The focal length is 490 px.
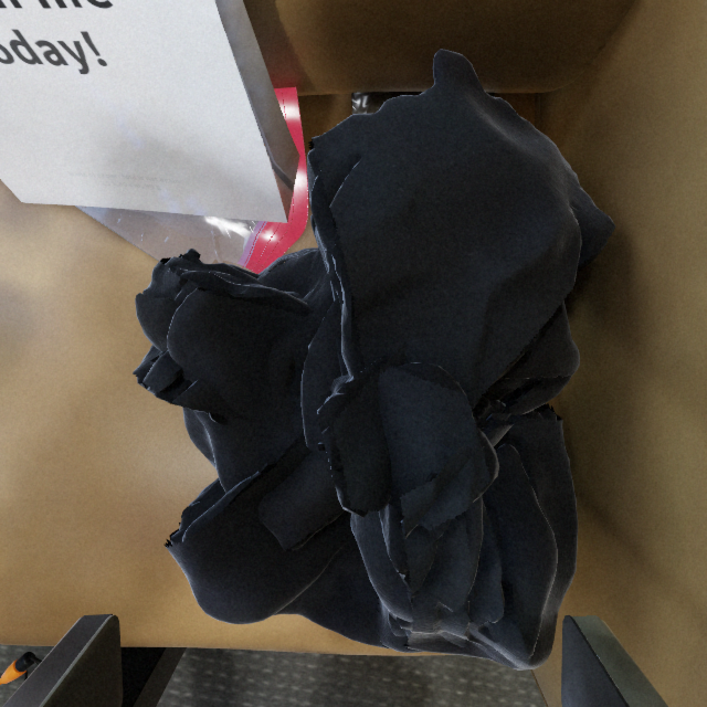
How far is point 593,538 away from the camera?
1.085 ft

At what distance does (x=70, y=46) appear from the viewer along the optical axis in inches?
10.39

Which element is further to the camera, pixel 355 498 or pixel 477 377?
pixel 477 377

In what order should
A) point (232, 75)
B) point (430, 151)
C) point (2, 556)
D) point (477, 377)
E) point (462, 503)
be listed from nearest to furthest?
point (462, 503), point (477, 377), point (430, 151), point (232, 75), point (2, 556)

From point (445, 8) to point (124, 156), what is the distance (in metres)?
0.228

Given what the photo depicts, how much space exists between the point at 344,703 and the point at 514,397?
921 millimetres

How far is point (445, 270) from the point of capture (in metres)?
0.224

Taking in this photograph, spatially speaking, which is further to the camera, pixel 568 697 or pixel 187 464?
pixel 187 464

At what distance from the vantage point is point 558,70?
1.138 feet

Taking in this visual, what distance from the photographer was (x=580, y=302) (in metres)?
0.357

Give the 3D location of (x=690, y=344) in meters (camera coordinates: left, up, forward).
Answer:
(-0.160, 0.004, 0.234)

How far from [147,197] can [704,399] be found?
37.9cm

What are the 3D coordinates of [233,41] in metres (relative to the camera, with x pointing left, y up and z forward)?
(0.065, 0.171, 0.270)

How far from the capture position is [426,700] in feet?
3.084

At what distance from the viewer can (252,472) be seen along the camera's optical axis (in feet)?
0.924

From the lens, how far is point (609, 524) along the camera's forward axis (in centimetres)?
31.0

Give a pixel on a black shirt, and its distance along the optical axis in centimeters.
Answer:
(411, 381), 20.2 centimeters

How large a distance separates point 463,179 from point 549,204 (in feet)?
0.160
